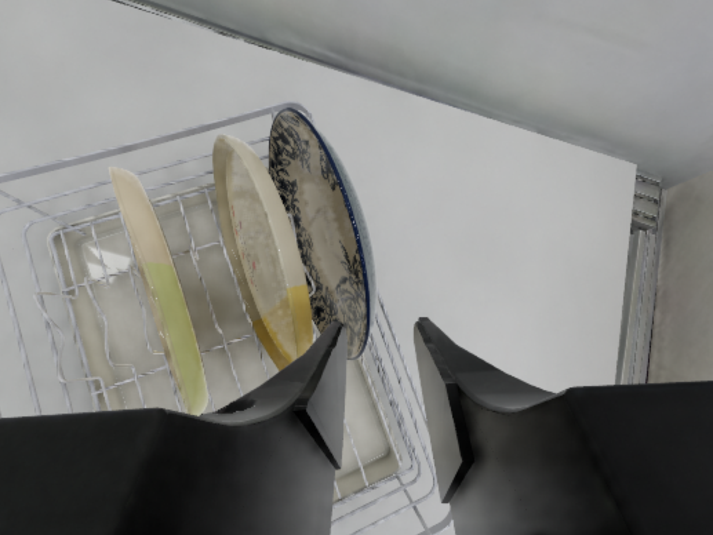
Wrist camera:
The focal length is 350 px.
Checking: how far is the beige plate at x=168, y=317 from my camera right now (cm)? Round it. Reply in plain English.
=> The beige plate at x=168, y=317 sits 21 cm from the camera.
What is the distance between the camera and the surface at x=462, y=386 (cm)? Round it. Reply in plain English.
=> Looking through the camera, the surface at x=462, y=386 is about 8 cm away.
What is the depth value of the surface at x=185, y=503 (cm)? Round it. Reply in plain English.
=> The surface at x=185, y=503 sits 4 cm from the camera.
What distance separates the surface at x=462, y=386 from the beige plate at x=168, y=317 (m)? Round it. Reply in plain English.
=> Between the surface at x=462, y=386 and the beige plate at x=168, y=317, the distance is 0.19 m.
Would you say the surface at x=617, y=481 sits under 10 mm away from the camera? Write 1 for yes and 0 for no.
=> 0
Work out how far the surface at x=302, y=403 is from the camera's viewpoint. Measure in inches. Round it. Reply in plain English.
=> The surface at x=302, y=403 has a depth from the camera of 3 in.
